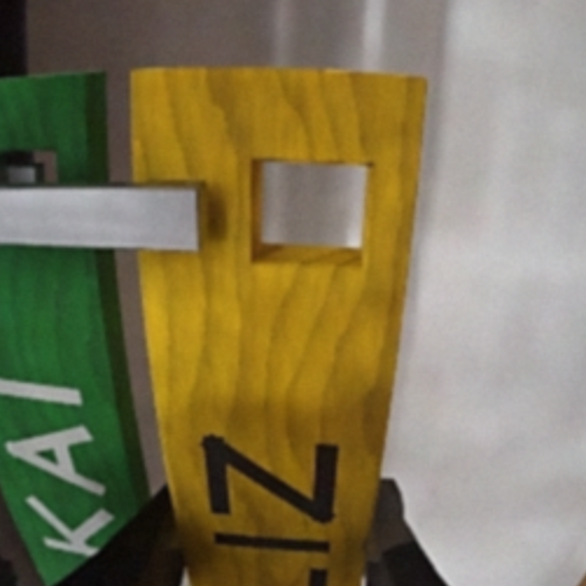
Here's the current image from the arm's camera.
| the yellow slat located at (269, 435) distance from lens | 8.1 cm |
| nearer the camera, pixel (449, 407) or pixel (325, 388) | Pixel (325, 388) |
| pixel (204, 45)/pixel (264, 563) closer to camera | Pixel (264, 563) |
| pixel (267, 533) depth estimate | 9.1 cm |
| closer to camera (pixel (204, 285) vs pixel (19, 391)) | Pixel (204, 285) |
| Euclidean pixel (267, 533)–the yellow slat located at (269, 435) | 2.4 cm |
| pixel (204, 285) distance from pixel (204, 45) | 43.6 cm |
